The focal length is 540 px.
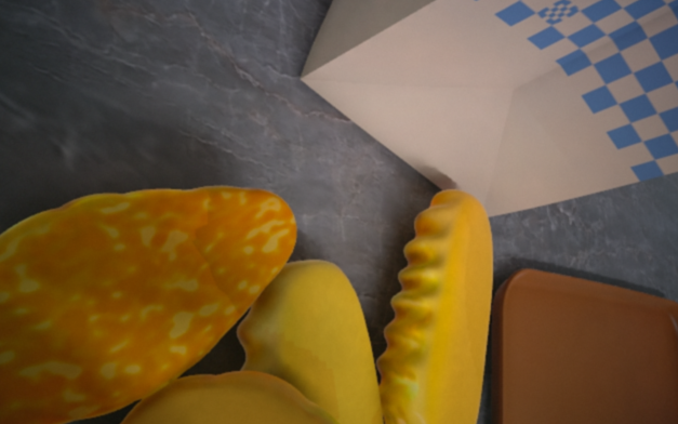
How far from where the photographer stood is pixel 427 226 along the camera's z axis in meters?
0.270

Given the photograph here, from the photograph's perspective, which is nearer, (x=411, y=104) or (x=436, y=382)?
(x=436, y=382)

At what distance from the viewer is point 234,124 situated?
0.245 meters

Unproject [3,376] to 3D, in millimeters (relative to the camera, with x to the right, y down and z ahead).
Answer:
(-91, 45, 146)

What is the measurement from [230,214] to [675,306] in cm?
43.4

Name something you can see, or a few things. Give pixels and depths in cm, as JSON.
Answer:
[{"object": "yellow fake bread", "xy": [449, 346], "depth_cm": 24.3}]

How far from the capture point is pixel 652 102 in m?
0.233

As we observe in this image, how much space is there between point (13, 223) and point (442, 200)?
0.190 meters

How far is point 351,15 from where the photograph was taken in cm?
25.0

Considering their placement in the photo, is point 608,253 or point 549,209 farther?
point 608,253

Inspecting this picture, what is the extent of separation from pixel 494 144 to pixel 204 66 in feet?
0.496

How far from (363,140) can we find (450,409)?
5.60 inches

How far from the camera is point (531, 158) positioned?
0.918ft

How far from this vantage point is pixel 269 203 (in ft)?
0.656

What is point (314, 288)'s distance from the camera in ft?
0.705

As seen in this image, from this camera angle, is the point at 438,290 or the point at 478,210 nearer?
the point at 438,290

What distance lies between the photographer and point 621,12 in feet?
0.682

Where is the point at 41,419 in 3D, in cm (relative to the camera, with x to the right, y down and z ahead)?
(-8.5, 5.9, 15.3)
